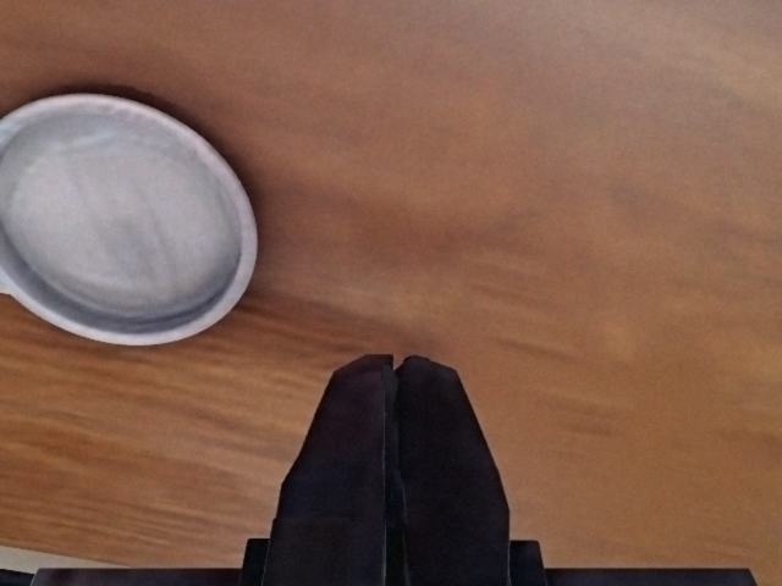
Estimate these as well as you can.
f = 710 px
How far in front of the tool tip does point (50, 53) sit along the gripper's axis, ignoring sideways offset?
53 mm more.

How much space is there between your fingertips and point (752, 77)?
Point (752, 77) is 103 mm away.

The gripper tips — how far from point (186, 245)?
approx 72 mm

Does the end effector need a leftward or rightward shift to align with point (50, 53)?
Hmm, left.

